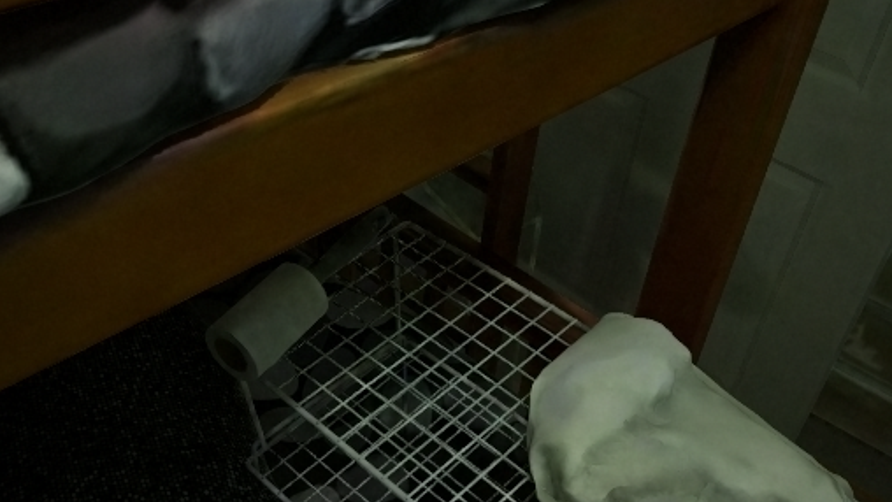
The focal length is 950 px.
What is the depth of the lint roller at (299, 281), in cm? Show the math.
Real span ≈ 6.0 cm
Endpoints: (281, 263), (326, 310)
Span in the image = √((326 − 281)² + (310 − 263)²) = 65 px
Depth = focal length × real span / span in the image = 950 × 6.0 / 65 = 87.7 cm
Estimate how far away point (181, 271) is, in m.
0.479
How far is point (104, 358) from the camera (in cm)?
112.4
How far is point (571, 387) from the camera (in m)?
0.748
